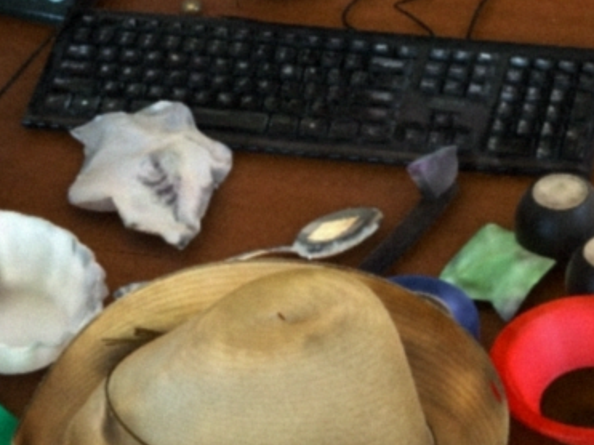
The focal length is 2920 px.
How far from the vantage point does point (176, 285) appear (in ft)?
6.717

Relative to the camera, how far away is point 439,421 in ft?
6.512

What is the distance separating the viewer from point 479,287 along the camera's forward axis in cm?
210.0

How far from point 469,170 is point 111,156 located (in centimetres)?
27.6

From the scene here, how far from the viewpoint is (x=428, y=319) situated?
2014 millimetres

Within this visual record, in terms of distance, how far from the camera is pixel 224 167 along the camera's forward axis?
224.0 centimetres

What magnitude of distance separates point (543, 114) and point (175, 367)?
473 mm

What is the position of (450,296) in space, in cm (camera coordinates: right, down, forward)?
(10.9, 5.3, 207.3)

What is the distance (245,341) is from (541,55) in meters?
0.497

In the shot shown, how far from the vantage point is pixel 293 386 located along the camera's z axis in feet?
6.189

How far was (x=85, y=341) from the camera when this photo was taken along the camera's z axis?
6.729 ft

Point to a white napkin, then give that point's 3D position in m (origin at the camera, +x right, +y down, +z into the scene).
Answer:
(135, 168), at (-0.122, -0.041, 2.213)

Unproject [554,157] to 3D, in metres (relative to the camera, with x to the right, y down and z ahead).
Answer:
(0.194, -0.049, 2.201)

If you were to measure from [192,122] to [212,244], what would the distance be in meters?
0.127

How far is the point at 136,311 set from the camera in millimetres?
2055

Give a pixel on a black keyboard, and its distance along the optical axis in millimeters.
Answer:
(404, 95), 2269 millimeters
